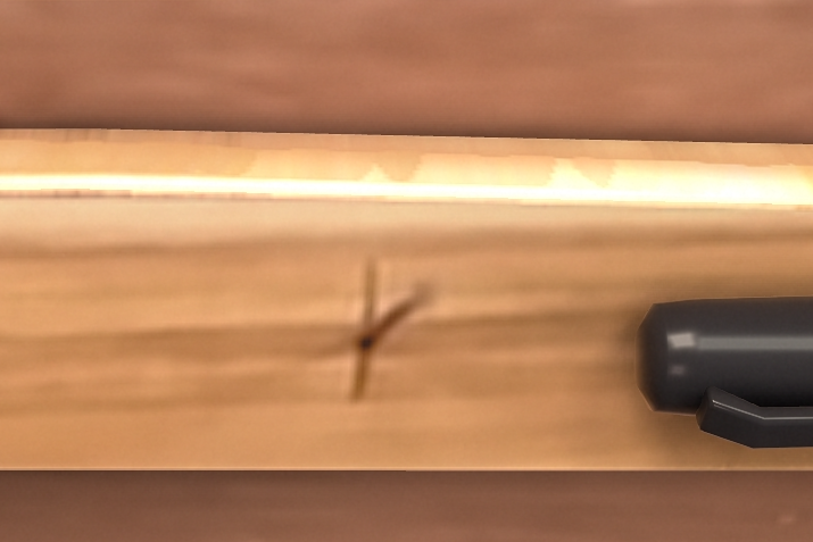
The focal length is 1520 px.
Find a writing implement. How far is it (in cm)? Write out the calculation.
Pixel: (804, 356)
Endpoints: (793, 295), (797, 447)
Apparent size = √((797 − 793)² + (447 − 295)²) = 152 px
Real size ≈ 1.2 cm
Depth = focal length × real size ÷ apparent size = 1520 × 1.2 ÷ 152 = 12.0 cm
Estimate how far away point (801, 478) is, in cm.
15.5
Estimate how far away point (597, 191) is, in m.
0.123
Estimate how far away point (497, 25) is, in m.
0.126
